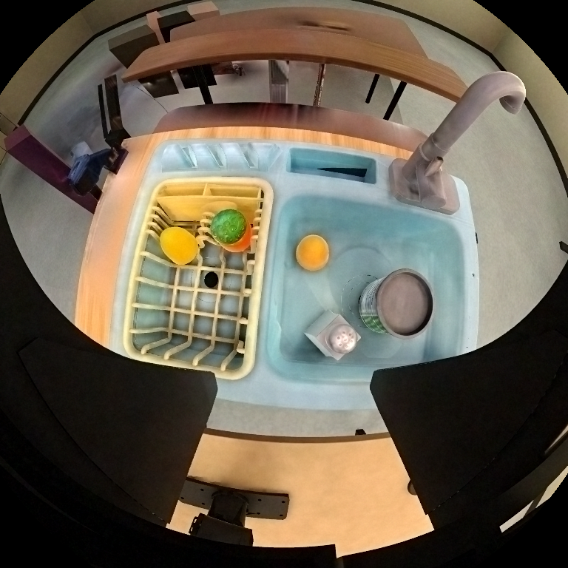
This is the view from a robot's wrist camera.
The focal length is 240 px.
[INFO] larger camera distance the blue clamp at pixel (81, 174) or the salt shaker at pixel (325, 331): blue clamp
[INFO] the yellow dish rack at pixel (188, 198) depth from viewpoint (cm): 20.7
[INFO] closer: the spot at pixel (52, 338) or the spot at pixel (203, 458): spot at pixel (52, 338)
[INFO] the faucet spout at pixel (475, 99) camera range (cm): 8.5
[INFO] the orange green toy at pixel (225, 227) vs the spot at pixel (245, 484) nearer: orange green toy at pixel (225, 227)
[INFO] sensor-to-spot at pixel (316, 480) distance (cm): 29.2
